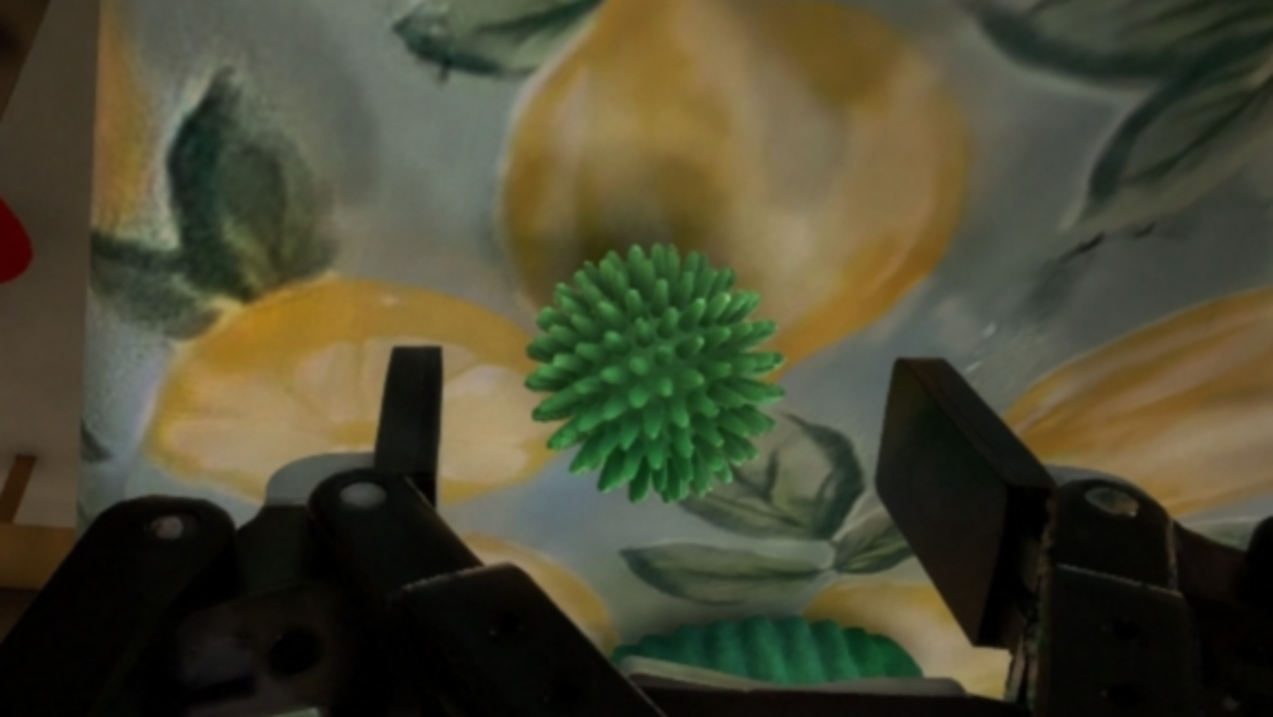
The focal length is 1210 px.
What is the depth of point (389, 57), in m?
0.17
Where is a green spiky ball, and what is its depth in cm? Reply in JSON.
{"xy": [644, 356], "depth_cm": 17.0}
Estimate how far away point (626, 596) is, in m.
0.27
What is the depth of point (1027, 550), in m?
0.13
